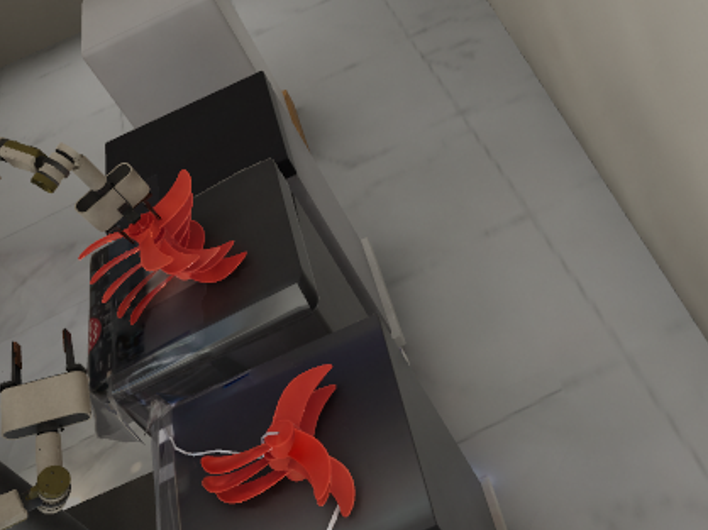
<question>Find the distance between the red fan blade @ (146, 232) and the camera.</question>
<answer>7.3 ft, roughly.</answer>
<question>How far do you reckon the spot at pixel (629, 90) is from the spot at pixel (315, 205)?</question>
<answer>Around 3.3 ft, point to point.</answer>
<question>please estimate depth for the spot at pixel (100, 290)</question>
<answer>The camera is 8.2 ft from the spot at pixel (100, 290).</answer>
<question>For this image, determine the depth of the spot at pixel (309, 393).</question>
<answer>I'd say 6.5 ft.</answer>
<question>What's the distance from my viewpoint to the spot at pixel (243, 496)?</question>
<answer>Roughly 6.3 ft.</answer>
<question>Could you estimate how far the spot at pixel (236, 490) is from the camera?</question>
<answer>Its depth is about 6.4 ft.</answer>
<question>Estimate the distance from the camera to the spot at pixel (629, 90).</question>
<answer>Close to 7.6 ft.</answer>
